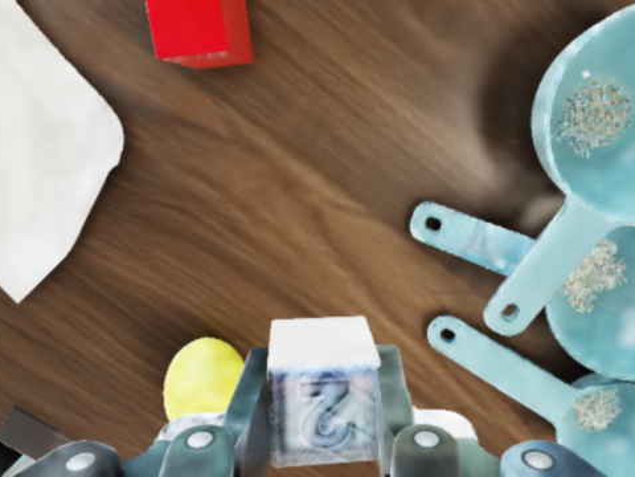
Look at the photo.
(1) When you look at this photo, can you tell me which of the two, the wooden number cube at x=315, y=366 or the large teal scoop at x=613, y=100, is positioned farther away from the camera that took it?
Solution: The large teal scoop
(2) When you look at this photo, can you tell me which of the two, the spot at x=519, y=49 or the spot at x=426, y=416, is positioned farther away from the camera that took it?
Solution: The spot at x=519, y=49
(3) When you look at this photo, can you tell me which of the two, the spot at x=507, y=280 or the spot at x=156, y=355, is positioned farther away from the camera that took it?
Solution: The spot at x=156, y=355
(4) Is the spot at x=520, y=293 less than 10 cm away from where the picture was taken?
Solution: Nope
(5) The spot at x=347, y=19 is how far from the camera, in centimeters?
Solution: 25.9 cm
